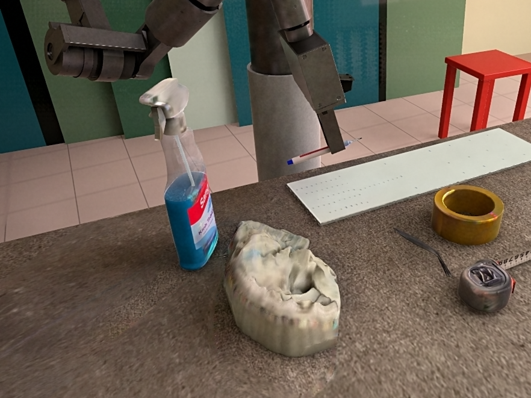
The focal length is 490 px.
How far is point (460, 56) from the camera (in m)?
2.507
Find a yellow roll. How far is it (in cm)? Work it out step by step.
Position in the image: (472, 225)
Edges: (432, 208), (500, 221)
Apparent span = √((500 - 432)² + (221 - 208)²) = 69 px
Real span ≈ 10.0 cm
Distance = focal length × real span / apparent span = 490 × 10.0 / 69 = 71.0 cm
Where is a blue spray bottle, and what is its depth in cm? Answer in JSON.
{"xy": [183, 150], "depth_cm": 62.1}
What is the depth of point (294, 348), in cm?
56.4
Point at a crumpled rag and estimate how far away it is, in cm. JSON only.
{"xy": [297, 317], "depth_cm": 55.7}
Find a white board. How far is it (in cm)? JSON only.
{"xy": [412, 170], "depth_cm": 91.8}
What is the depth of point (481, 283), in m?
0.611
